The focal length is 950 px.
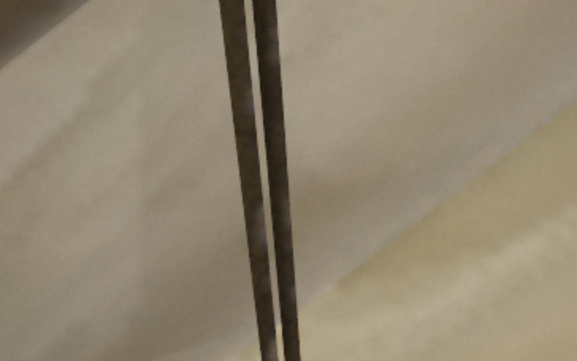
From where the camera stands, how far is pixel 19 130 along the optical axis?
0.657ft

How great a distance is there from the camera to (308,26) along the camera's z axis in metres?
0.220

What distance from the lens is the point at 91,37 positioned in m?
0.190

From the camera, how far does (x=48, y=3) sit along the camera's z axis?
179 mm

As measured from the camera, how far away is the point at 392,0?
23.0cm

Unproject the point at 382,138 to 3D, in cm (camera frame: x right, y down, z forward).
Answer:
(2.8, -1.3, 28.1)

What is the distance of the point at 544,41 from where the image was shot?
29.1 centimetres

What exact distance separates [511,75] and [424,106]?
0.116 ft

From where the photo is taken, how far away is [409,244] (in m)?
0.367

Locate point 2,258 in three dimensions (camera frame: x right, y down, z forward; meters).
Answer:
(-0.069, 0.019, 0.230)

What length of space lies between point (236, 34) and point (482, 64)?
0.229m

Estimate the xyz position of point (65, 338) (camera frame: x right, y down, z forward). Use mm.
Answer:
(-63, 45, 273)

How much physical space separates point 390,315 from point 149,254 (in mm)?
153

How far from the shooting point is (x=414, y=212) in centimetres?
34.3

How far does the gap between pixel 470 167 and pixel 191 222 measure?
0.393 feet

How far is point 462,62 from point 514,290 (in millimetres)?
168

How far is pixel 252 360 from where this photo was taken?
0.377 m
